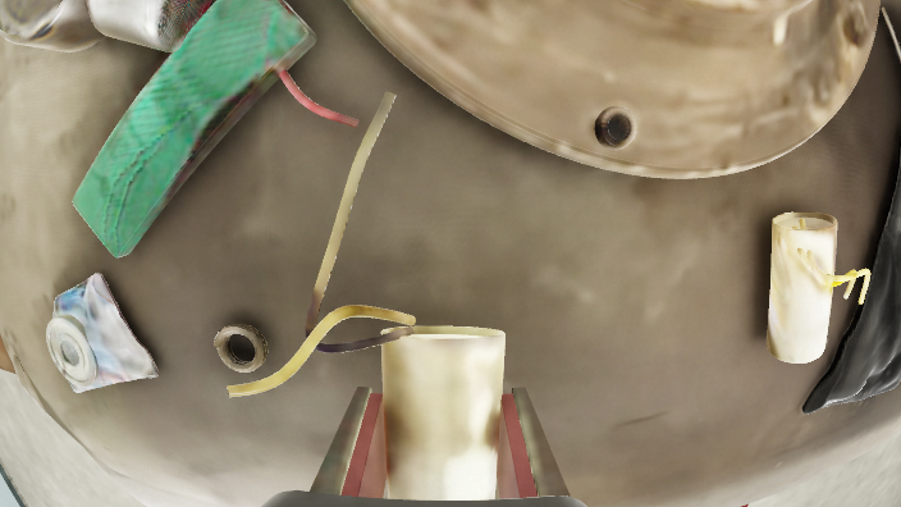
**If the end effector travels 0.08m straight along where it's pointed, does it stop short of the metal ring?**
no

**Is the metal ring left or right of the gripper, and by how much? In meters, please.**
Estimate: 0.065m to the left.

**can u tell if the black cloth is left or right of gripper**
Right, that's it.

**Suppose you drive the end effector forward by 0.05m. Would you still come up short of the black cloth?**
no

